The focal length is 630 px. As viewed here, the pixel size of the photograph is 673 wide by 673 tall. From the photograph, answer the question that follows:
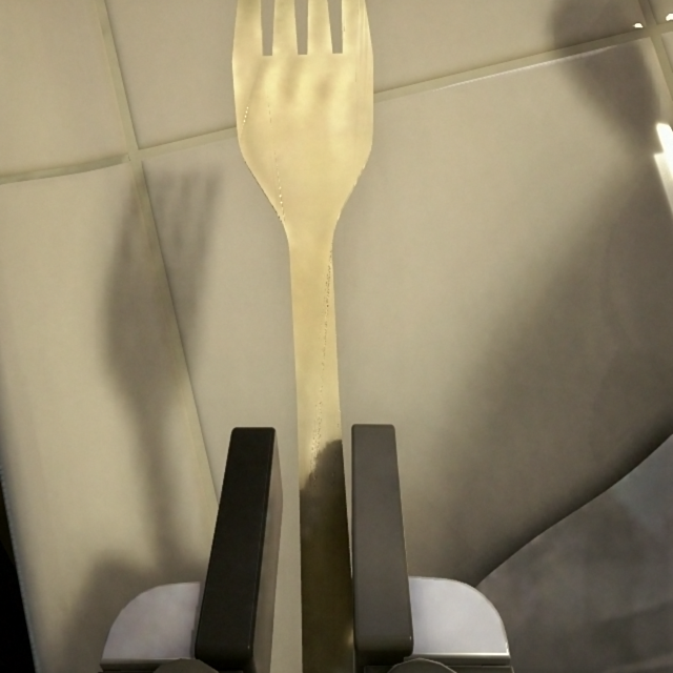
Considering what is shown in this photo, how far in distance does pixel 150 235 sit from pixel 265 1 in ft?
0.25

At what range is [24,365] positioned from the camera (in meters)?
0.17

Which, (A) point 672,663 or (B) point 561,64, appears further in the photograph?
(B) point 561,64

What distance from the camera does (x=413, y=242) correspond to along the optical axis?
0.17 meters

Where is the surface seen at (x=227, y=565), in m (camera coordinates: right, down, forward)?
(-0.014, 0.030, 0.083)

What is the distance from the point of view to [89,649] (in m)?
0.16

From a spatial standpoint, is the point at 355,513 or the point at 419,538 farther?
the point at 419,538

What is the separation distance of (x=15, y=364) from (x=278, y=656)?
0.10 metres

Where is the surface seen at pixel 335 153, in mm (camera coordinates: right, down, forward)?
(0, -31, 108)

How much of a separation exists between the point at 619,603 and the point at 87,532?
13.5 centimetres

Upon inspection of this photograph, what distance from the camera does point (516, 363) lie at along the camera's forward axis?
17.0 cm

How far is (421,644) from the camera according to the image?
0.251 ft

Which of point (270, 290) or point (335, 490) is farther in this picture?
point (270, 290)

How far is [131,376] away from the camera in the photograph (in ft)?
0.56

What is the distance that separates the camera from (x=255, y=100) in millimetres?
110

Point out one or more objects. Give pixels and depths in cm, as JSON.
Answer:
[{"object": "fork", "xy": [309, 146], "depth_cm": 10.8}]

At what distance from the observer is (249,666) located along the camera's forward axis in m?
0.08

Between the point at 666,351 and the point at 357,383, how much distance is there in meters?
0.08
